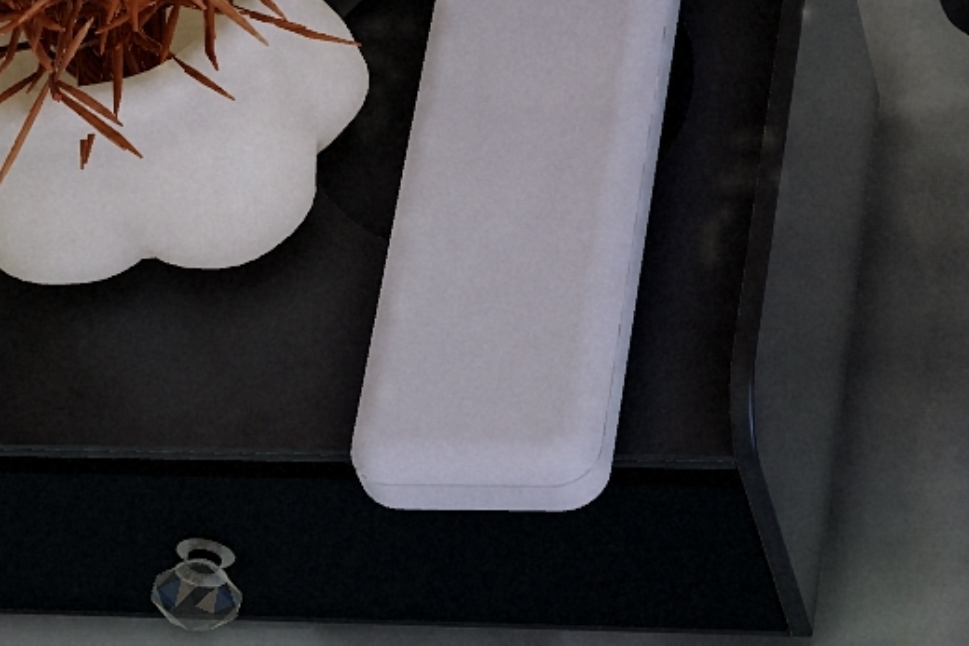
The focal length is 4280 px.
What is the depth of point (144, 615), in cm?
91.4
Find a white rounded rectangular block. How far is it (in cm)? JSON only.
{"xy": [526, 222], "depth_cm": 84.3}
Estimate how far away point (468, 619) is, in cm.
89.2
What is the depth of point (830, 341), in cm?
89.2
